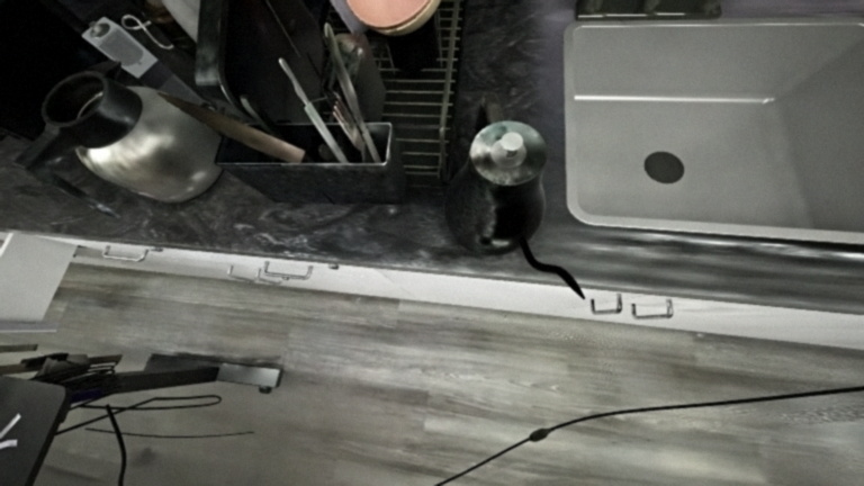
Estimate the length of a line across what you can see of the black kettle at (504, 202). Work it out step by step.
Real size ≈ 13.5 cm
Opposite edges: (445, 218), (544, 193)
Size in the image = √((544 − 445)² + (218 − 193)²) = 102 px
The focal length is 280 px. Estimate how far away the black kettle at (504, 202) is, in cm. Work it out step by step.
Depth = focal length × real size / size in the image = 280 × 13.5 / 102 = 37.1 cm
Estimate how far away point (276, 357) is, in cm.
126.0
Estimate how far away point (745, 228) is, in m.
0.403
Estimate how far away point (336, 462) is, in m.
1.119
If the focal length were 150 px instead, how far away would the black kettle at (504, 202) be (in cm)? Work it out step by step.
Depth = focal length × real size / size in the image = 150 × 13.5 / 102 = 19.9 cm
